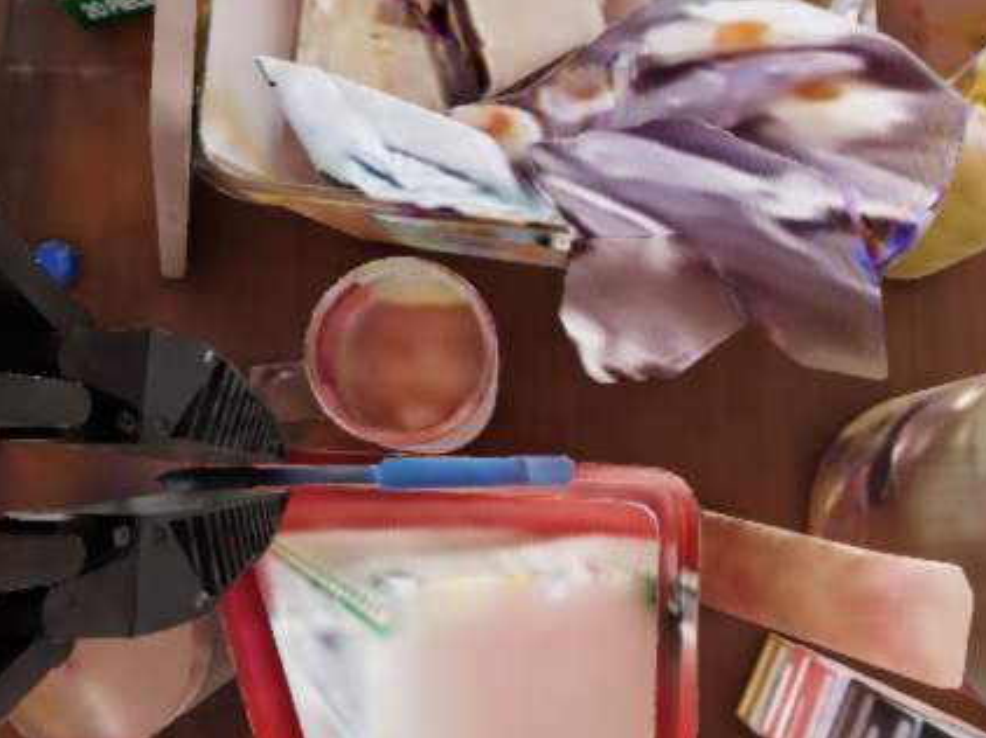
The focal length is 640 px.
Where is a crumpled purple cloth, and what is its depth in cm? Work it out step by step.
Location: (713, 220)
Edges: (561, 301), (948, 83)
Size in pixels = sqrt((948 - 561)^2 + (301 - 83)^2) = 444 px
Real size: about 15.0 cm
Distance from the camera = focal length * real size / size in pixels = 640 * 15.0 / 444 = 21.6 cm
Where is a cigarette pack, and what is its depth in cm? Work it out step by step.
Location: (748, 713)
Edges: (750, 727), (777, 636)
Size in pixels = sqrt((777 - 750)^2 + (727 - 636)^2) = 95 px
Real size: about 4.3 cm
Distance from the camera = focal length * real size / size in pixels = 640 * 4.3 / 95 = 29.0 cm
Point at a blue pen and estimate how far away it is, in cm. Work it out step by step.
Location: (414, 468)
Edges: (161, 474), (574, 474)
Size in pixels = 574 - 161 = 413 px
Real size: about 11.3 cm
Distance from the camera = focal length * real size / size in pixels = 640 * 11.3 / 413 = 17.5 cm
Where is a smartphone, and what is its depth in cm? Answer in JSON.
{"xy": [176, 148], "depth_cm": 19.8}
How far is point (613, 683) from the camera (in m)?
0.217
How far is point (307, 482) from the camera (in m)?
0.178
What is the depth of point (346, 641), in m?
0.216
